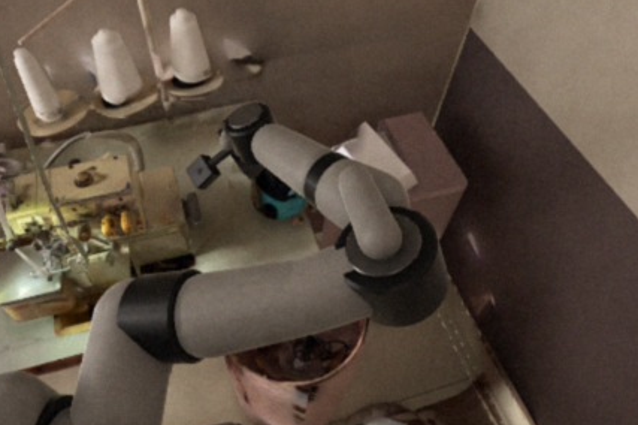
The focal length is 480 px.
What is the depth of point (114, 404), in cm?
40.8
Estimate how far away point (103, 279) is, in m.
0.841
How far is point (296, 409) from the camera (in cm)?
108.2
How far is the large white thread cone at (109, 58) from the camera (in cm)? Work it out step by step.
Real span ~ 14.7 cm
Opposite edges: (98, 33), (129, 104)
Apparent span = sqrt((129 - 98)**2 + (104 - 33)**2) = 77 px
Distance = focal length * real span / apparent span = 480 * 14.7 / 77 = 91.6 cm
